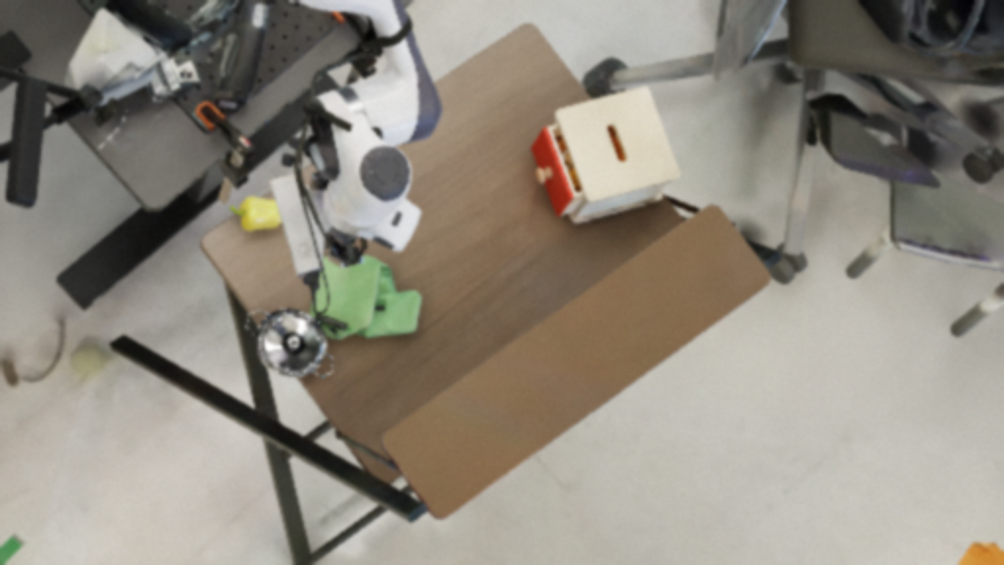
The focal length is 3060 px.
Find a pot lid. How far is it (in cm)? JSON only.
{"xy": [289, 346], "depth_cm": 438.8}
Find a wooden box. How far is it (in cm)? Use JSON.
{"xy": [579, 134], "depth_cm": 450.1}
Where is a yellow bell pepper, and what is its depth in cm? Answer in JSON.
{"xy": [267, 210], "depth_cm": 443.6}
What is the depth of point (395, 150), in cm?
395.1
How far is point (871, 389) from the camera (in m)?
5.37
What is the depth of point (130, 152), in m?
4.45
